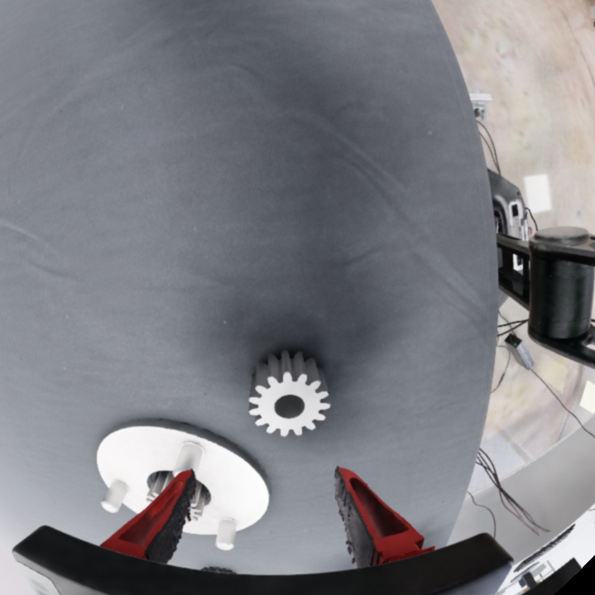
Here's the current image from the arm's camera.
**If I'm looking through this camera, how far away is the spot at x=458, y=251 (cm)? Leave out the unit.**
16.2

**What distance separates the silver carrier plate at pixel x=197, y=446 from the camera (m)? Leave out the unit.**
0.173

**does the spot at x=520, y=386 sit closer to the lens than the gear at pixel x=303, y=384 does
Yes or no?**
no

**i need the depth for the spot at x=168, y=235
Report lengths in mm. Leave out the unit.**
146

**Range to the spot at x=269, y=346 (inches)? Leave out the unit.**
6.6

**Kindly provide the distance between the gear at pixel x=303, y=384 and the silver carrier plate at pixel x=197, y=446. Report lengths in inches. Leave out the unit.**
3.5

